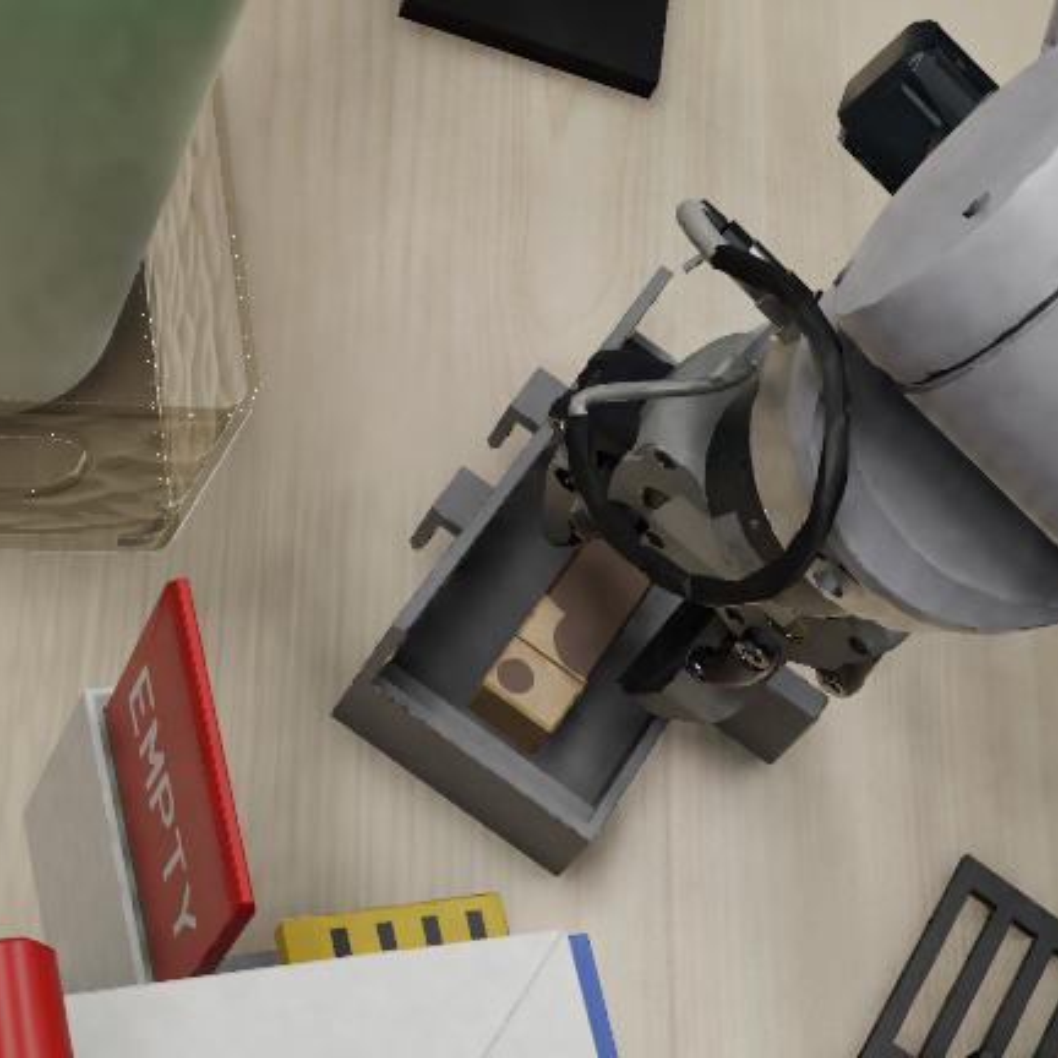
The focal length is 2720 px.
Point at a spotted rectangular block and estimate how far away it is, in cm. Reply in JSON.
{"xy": [525, 701], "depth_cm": 68.8}
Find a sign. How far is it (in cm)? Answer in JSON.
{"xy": [162, 691], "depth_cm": 46.6}
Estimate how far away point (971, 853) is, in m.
0.747
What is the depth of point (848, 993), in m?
0.711
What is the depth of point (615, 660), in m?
0.724
